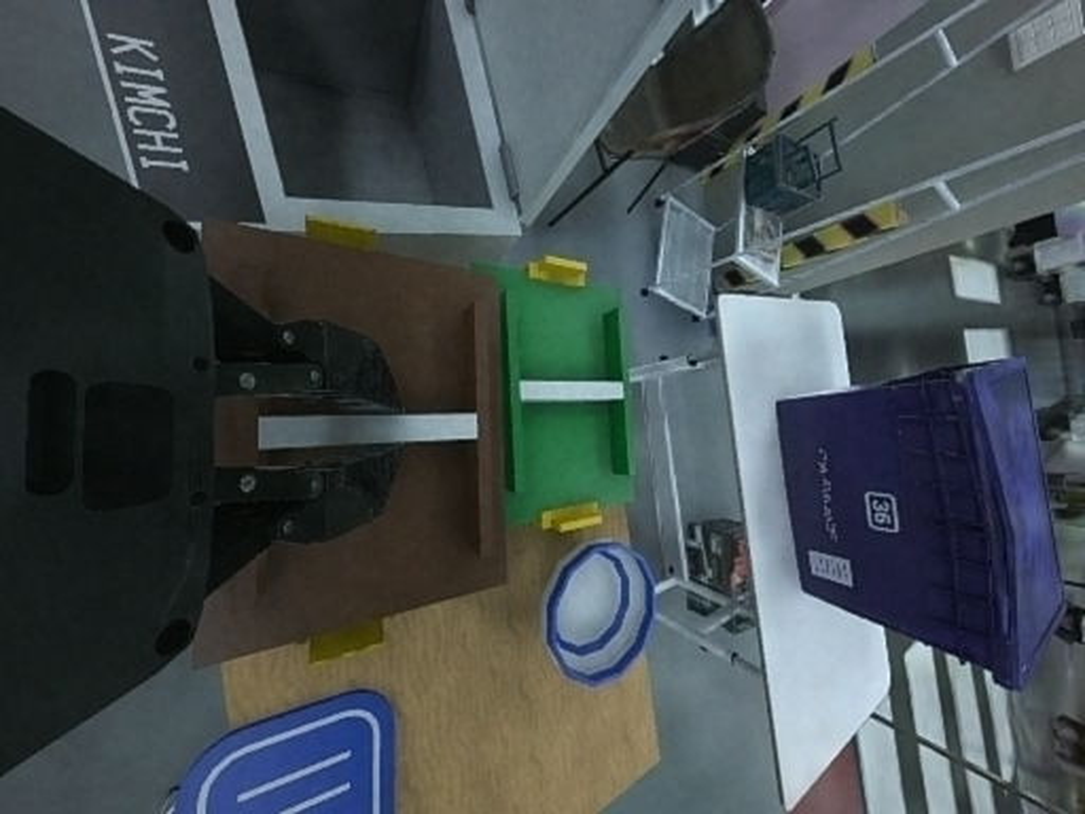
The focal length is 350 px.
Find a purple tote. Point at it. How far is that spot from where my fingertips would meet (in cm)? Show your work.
Where the fingertips would meet: pixel (391, 429), depth ≈ 19.4 cm
Purple tote: pixel (895, 522), depth ≈ 68.1 cm
Ahead = object depth - fingertip depth = 68.1 - 19.4 = 48.7 cm
Right of the fingertips ≈ 76.9 cm
Down from the fingertips ≈ 21.2 cm
Distance = √(ahead² + right² + down²) = √(48.7² + 76.9² + 21.2²) = 93.5 cm
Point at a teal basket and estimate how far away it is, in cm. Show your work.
Location: (783, 193)
Edge pixels: (783, 133), (806, 207)
Apparent size = √((806 - 783)² + (207 - 133)²) = 77 px
True size ≈ 29.8 cm
Distance = focal length × true size / apparent size = 350 × 29.8 / 77 = 135.5 cm
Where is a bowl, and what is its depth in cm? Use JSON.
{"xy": [594, 603], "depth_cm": 35.0}
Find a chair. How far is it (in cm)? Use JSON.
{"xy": [641, 130], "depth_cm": 124.1}
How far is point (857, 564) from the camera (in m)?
0.742
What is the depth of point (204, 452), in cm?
6.4
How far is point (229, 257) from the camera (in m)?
0.171
